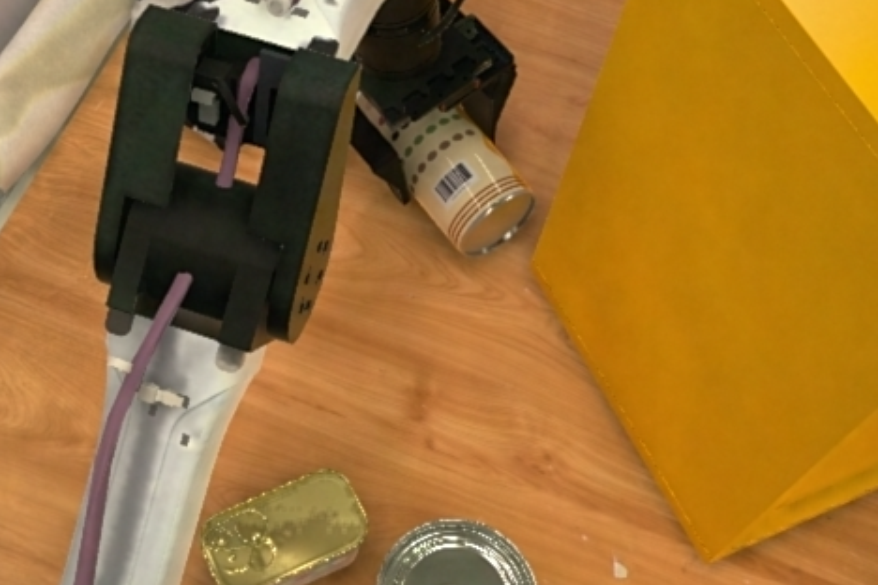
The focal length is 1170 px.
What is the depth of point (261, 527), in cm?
70.1
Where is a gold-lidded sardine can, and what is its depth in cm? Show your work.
Pixel: (291, 537)
Edge pixels: (210, 571), (360, 504)
Size in pixels = sqrt((360 - 210)^2 + (571 - 504)^2) = 164 px
True size ≈ 9.8 cm
Depth = focal length * true size / size in pixels = 1170 * 9.8 / 164 = 69.9 cm
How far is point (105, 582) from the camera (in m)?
0.522
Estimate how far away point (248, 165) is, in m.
0.874
